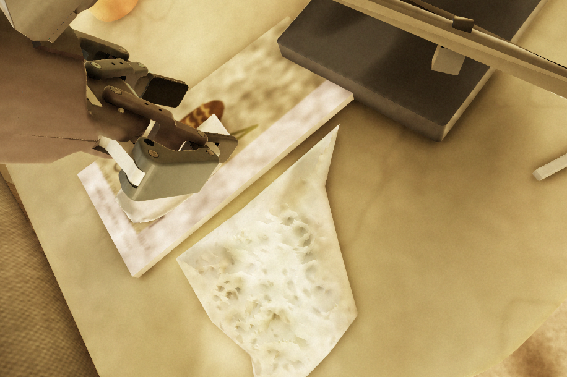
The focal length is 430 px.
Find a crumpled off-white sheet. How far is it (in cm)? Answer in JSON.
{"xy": [285, 238], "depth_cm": 29.7}
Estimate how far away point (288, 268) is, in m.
0.30
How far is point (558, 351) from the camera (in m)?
0.75
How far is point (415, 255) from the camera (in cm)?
30.1
